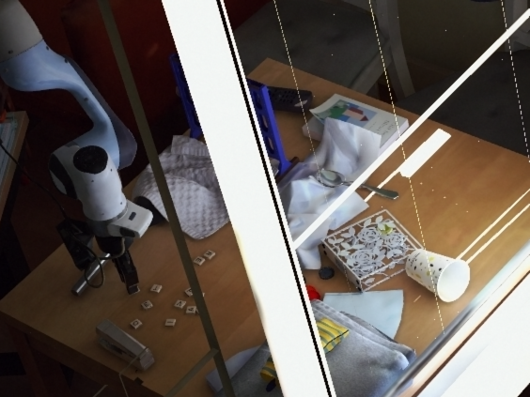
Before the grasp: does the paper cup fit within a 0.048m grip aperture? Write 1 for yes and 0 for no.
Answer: 0
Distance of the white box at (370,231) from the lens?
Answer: About 4.41m.
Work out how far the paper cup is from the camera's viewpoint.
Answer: About 4.27m.
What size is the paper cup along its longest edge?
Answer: About 0.13m.
